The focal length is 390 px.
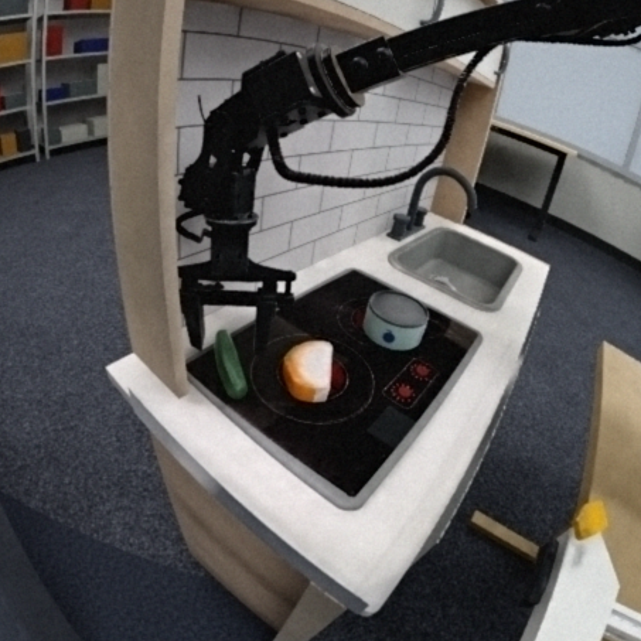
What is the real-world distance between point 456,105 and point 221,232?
172mm

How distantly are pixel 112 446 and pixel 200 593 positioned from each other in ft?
1.320

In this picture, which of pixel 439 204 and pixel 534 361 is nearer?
pixel 439 204

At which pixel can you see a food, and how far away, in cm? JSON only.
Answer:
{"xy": [307, 381], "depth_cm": 29.9}

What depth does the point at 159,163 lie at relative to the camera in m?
0.182

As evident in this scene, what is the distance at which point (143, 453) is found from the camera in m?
0.790

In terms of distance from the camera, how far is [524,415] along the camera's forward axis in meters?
1.073

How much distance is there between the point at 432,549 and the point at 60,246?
181.6 cm

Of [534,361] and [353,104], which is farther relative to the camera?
[534,361]

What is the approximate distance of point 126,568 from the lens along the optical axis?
56.9 cm

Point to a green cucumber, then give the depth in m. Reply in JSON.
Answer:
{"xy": [237, 382], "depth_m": 0.289}

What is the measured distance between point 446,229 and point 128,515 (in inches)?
33.72

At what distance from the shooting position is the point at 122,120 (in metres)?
0.193

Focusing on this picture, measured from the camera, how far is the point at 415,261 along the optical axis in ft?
2.084

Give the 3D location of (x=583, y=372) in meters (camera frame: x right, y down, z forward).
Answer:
(1.057, 0.211, 1.297)

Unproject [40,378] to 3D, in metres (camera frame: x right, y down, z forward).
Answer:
(-0.789, 0.166, 0.884)

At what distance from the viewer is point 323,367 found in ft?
1.032

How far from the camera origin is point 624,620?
15.2cm

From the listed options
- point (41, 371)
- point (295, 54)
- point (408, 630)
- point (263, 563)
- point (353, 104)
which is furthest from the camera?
point (41, 371)
